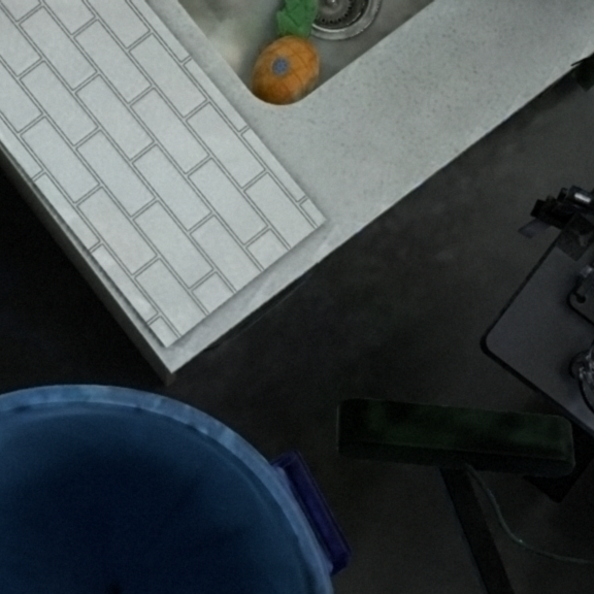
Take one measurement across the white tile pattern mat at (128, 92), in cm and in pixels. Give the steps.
Actual span ≈ 21.8 cm
Edge pixels: (27, 174), (184, 48)
Span in pixels = √((184 − 27)² + (174 − 48)²) = 201 px
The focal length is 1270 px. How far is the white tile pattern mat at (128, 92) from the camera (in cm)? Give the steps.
Distance from the camera = focal length × actual span ÷ span in pixels = 1270 × 21.8 ÷ 201 = 137.7 cm
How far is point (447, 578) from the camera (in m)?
2.164
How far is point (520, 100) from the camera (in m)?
1.370
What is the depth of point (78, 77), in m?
1.368
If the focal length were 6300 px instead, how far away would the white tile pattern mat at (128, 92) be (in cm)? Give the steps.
Distance from the camera = focal length × actual span ÷ span in pixels = 6300 × 21.8 ÷ 201 = 683.3 cm
